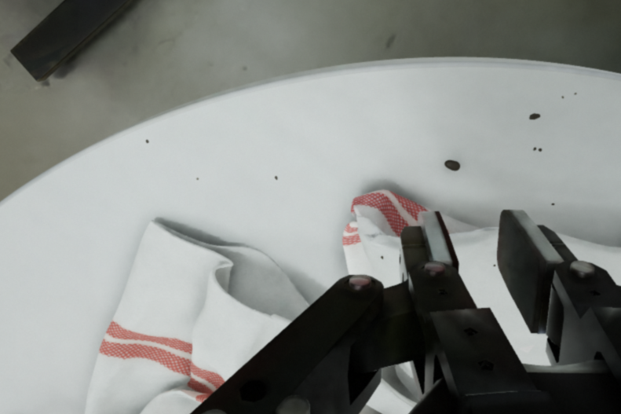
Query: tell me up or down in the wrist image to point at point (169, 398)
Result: Going by the hand-eye camera, the hand must shift toward point (169, 398) down.
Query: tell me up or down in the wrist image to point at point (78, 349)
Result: Going by the hand-eye camera, the hand must shift toward point (78, 349) down.
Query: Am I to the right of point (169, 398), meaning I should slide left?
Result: Yes.
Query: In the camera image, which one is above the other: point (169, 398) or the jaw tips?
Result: In the camera image, the jaw tips are above point (169, 398).
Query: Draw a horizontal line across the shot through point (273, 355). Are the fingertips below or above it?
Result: In the shot, the fingertips are above point (273, 355).
